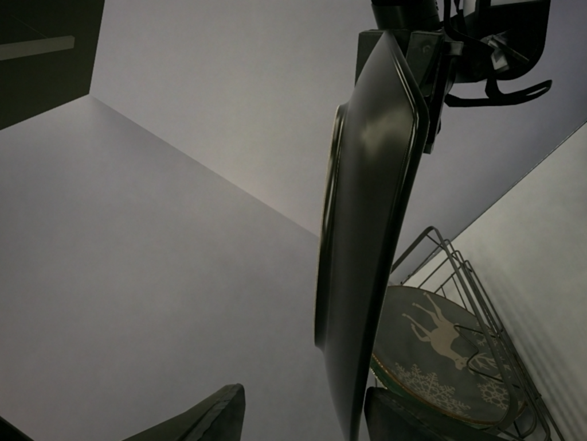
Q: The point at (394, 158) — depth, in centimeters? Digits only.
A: 9.0
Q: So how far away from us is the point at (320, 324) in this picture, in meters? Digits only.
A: 0.147
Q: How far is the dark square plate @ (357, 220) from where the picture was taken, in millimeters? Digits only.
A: 106
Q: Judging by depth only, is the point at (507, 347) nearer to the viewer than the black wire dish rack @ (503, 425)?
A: Nope
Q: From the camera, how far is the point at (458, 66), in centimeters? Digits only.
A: 36.5
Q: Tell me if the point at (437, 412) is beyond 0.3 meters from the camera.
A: Yep
